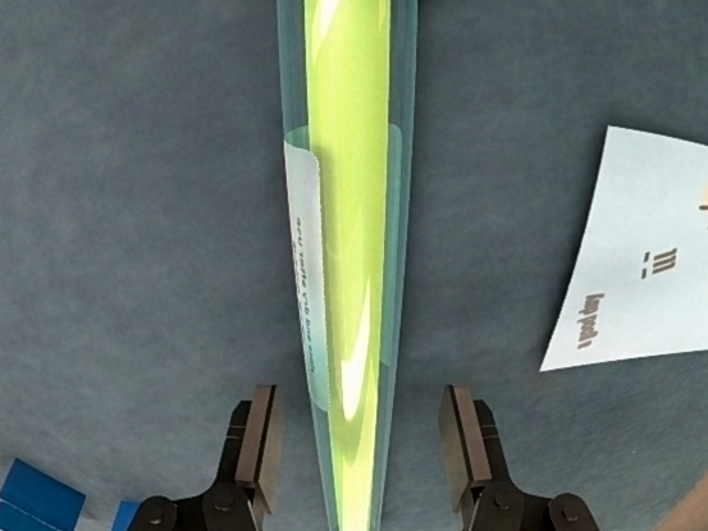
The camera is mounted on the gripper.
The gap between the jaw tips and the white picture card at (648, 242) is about 11.2 centimetres.
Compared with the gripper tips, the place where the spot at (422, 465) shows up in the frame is lower.
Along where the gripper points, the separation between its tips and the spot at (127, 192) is 2.2 centimetres.
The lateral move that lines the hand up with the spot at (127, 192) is 7.1 centimetres left.
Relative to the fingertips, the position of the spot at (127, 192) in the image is higher.
